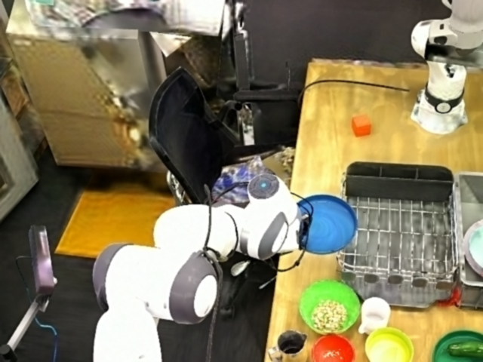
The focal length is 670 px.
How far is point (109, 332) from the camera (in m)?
1.024
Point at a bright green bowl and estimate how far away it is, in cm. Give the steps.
Location: (323, 289)
Edge pixels: (309, 286), (350, 326)
Apparent size = sqrt((350 - 309)**2 + (326 - 286)**2) = 57 px
Physical size ~ 15.0 cm
Depth = focal length * physical size / apparent size = 670 * 15.0 / 57 = 176.3 cm
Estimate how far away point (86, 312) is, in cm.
276.3
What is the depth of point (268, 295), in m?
2.751
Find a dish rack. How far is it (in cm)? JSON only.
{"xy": [401, 279], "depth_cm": 173.6}
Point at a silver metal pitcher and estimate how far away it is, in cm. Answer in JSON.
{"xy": [291, 348], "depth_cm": 175.6}
